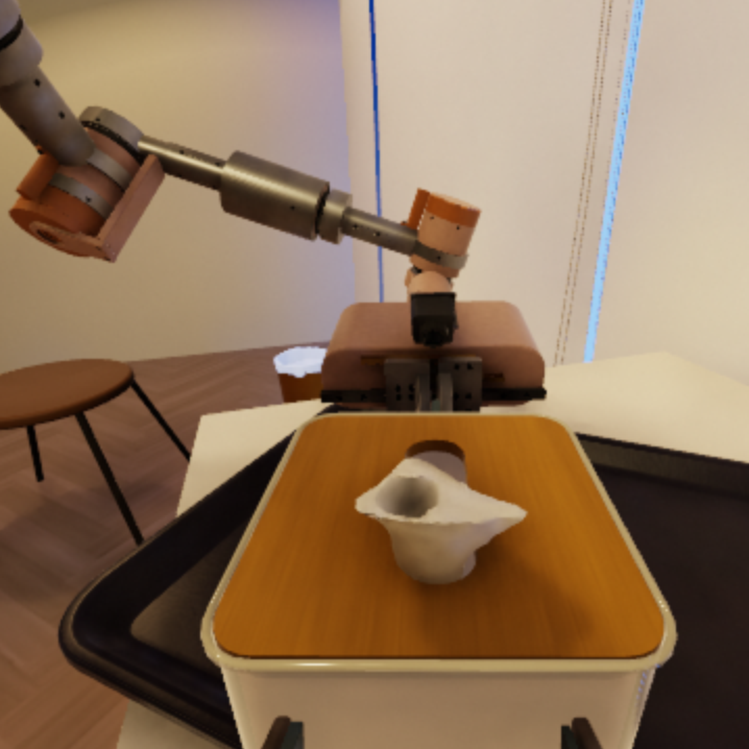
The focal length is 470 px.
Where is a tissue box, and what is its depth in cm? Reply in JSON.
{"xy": [462, 702], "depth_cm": 11.2}
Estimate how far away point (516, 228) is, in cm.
111.3
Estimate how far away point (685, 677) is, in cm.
22.3
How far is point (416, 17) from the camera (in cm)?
149.4
